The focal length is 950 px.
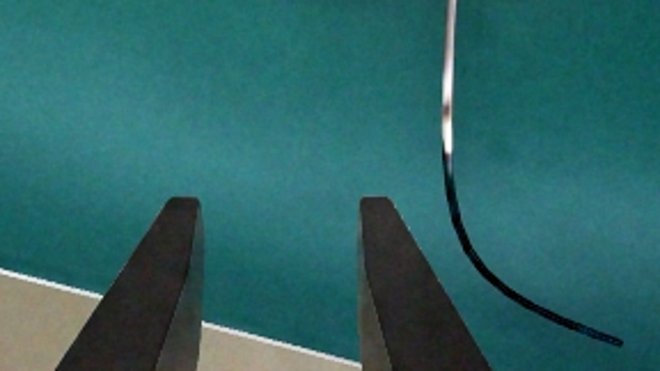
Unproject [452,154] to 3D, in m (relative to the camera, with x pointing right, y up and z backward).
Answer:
(0.027, 0.007, -0.212)

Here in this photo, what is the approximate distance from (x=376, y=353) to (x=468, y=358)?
0.51 inches

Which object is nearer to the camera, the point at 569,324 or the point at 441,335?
the point at 441,335

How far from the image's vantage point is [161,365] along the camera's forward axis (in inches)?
4.14

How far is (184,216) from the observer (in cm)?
12.2

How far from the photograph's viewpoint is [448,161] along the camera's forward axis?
0.212m

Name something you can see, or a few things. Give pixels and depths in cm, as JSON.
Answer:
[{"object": "thin curved strand", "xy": [608, 337], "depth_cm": 23.5}]

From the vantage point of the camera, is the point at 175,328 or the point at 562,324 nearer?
the point at 175,328

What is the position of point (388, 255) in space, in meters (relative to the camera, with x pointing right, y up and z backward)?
(0.007, -0.008, -0.116)

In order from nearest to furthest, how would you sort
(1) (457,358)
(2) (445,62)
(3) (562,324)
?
(1) (457,358), (2) (445,62), (3) (562,324)

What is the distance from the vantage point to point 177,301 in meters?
0.110

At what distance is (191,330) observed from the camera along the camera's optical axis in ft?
0.393

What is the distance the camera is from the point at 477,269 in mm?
224

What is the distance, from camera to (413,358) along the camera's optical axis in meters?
0.103

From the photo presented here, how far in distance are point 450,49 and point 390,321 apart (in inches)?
4.13

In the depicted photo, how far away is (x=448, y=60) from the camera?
202mm

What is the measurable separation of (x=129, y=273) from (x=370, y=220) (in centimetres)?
3.1
